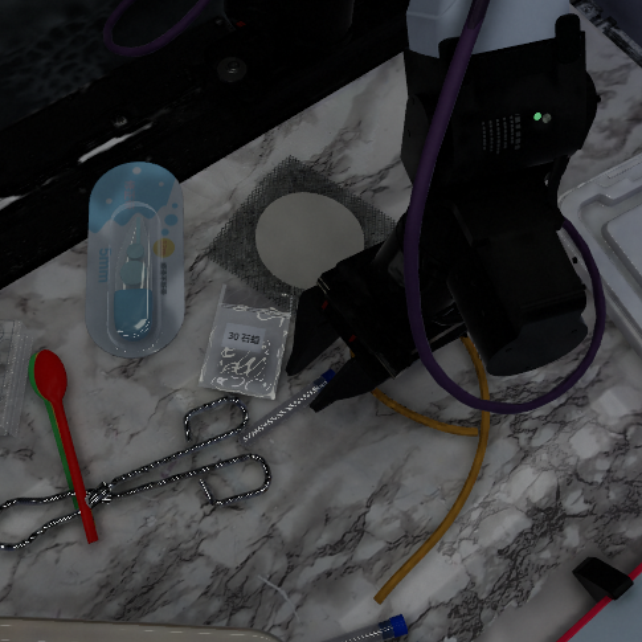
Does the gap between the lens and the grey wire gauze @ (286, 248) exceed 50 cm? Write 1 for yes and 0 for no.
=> 1
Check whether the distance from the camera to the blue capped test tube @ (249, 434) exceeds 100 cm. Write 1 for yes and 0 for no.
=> 0
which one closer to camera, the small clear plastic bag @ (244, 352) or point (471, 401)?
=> Point (471, 401) is the nearer one.
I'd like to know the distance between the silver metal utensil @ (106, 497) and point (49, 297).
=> It's about 16.4 cm.
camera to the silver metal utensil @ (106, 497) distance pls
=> About 54.4 cm.
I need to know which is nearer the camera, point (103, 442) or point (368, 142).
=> Point (103, 442) is nearer the lens.
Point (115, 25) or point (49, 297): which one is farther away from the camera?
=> Point (115, 25) is deeper.
